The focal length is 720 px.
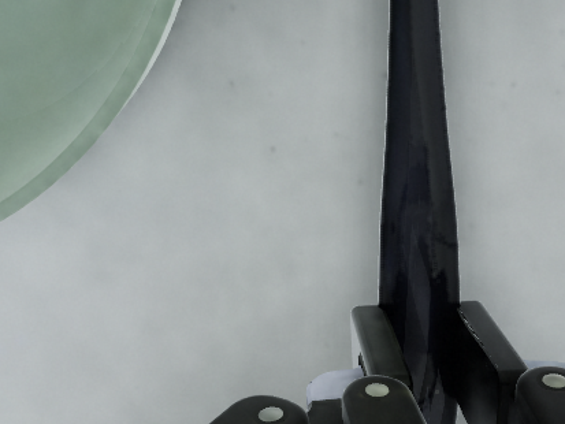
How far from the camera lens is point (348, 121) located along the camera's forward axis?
0.193 m

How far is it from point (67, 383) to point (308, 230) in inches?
3.38

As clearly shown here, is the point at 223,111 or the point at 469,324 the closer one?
the point at 469,324

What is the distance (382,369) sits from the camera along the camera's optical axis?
13.3 centimetres

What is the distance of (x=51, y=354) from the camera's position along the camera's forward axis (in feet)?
0.693

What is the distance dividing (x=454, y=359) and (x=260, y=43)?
0.095m

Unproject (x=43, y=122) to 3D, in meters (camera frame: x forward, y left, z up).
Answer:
(0.180, 0.060, 0.023)

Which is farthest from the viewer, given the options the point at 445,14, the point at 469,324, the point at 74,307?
the point at 74,307

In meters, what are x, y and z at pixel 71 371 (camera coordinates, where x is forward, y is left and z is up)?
(0.212, 0.062, -0.047)

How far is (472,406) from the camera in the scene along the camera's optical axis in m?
0.148

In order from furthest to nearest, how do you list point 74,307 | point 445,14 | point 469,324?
1. point 74,307
2. point 445,14
3. point 469,324

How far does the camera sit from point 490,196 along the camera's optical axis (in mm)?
193

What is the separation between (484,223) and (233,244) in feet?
0.225

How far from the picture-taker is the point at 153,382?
21.0cm

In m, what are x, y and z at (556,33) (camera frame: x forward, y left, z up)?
(0.185, -0.069, 0.045)

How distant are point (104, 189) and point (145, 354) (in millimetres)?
50

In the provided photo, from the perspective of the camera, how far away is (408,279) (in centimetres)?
15.7

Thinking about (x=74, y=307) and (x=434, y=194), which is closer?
(x=434, y=194)

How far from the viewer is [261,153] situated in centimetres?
19.7

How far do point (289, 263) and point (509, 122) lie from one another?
0.069 m

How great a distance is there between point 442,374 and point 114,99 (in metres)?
0.093

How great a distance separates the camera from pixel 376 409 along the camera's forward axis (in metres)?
0.116

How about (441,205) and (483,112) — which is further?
(483,112)
